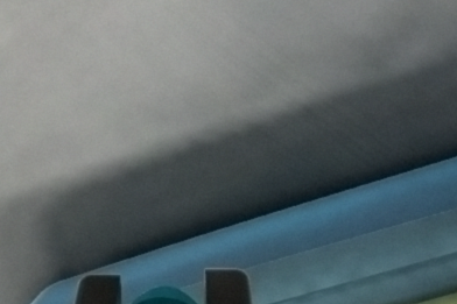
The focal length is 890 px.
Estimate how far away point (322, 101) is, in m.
0.319
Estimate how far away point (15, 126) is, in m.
0.337
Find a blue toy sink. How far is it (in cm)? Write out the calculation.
Position in the image: (357, 290)
Edge pixels: (400, 225), (422, 301)
Size in pixels = sqrt((422 - 400)^2 + (301 - 225)^2) = 79 px
True size: about 2.2 cm
Distance from the camera = focal length * true size / size in pixels = 890 * 2.2 / 79 = 24.8 cm
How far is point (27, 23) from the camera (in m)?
0.321
